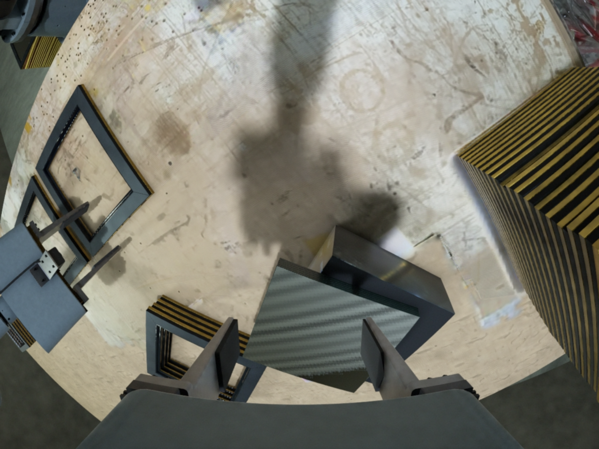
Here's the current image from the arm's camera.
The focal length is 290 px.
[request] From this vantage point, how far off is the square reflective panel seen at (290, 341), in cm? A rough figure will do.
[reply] 32 cm
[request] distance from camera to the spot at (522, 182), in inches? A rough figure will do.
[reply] 6 in
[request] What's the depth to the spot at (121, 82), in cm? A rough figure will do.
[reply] 31 cm
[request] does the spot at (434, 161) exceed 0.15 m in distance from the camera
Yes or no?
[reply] yes
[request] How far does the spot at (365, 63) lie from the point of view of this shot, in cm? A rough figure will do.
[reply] 27 cm
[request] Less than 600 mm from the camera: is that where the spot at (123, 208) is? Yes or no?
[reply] yes
